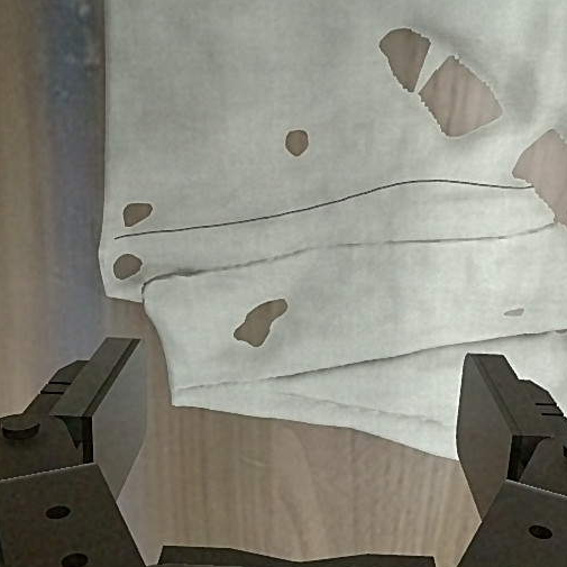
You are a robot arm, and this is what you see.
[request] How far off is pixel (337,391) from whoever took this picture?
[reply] 28.4 cm
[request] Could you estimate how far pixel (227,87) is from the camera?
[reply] 25.1 cm
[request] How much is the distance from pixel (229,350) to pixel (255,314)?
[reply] 1.7 cm
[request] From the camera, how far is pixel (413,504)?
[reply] 30.3 cm
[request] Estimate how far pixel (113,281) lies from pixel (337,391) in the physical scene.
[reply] 8.8 cm
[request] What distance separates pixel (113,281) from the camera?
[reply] 27.9 cm
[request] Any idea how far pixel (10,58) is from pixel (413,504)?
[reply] 21.4 cm
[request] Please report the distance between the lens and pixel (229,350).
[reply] 28.6 cm
